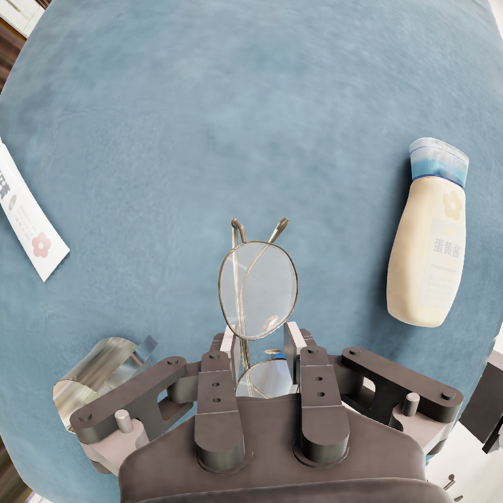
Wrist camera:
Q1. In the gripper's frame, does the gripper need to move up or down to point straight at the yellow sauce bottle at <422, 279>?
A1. up

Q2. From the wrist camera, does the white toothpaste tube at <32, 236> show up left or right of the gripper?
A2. left

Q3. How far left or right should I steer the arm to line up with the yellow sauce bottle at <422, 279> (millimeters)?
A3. right by 122

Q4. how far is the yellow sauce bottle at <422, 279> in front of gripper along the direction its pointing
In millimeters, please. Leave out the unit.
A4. 22

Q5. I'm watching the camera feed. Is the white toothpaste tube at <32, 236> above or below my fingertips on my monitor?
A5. Above

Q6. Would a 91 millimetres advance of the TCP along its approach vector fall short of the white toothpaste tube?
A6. No

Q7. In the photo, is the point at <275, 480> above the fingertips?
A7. No

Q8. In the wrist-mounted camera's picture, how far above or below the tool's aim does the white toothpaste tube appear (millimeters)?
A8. up by 64

